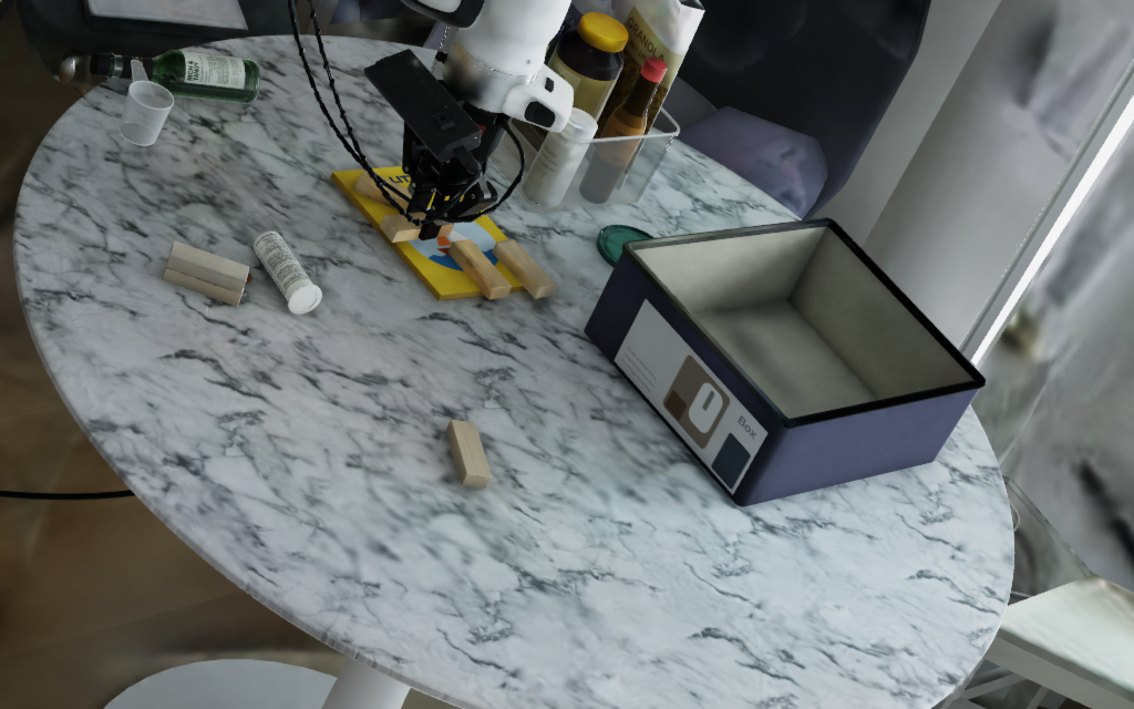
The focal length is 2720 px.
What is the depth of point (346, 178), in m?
2.79
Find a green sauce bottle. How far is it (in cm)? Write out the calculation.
Location: (212, 85)
Opposite edges: (110, 65), (260, 82)
Span in pixels = sqrt((260 - 110)^2 + (82 - 65)^2) = 151 px
True span: about 15.8 cm
Distance = focal length * true span / span in pixels = 2720 * 15.8 / 151 = 284.6 cm
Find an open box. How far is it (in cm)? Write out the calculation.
Location: (769, 394)
Opposite edges: (666, 237), (889, 471)
Span in pixels = sqrt((889 - 666)^2 + (471 - 237)^2) = 323 px
True span: about 32.7 cm
Distance = focal length * true span / span in pixels = 2720 * 32.7 / 323 = 275.4 cm
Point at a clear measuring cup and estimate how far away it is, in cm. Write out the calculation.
Location: (146, 98)
Opposite edges: (126, 100), (170, 108)
Span in pixels = sqrt((170 - 126)^2 + (108 - 100)^2) = 45 px
True span: about 4.4 cm
Distance = focal length * true span / span in pixels = 2720 * 4.4 / 45 = 266.0 cm
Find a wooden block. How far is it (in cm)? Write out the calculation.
Location: (475, 257)
Opposite edges: (455, 241), (503, 296)
Span in pixels = sqrt((503 - 455)^2 + (296 - 241)^2) = 73 px
True span: about 7.7 cm
Distance = focal length * true span / span in pixels = 2720 * 7.7 / 73 = 286.9 cm
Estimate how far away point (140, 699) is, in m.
3.17
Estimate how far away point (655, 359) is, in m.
2.68
